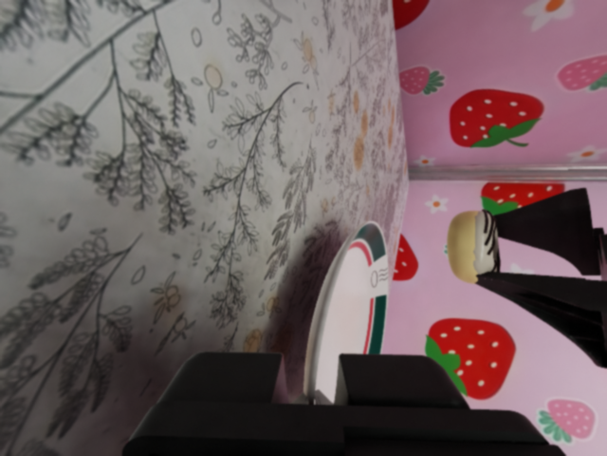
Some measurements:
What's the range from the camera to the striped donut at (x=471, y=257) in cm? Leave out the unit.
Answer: 19.5
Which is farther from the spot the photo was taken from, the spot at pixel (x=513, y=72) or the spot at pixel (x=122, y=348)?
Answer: spot at pixel (x=513, y=72)
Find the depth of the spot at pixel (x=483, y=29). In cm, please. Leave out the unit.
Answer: 38.4
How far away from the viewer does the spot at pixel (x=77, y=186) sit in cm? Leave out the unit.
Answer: 6.7
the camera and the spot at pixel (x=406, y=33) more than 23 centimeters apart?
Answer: Yes
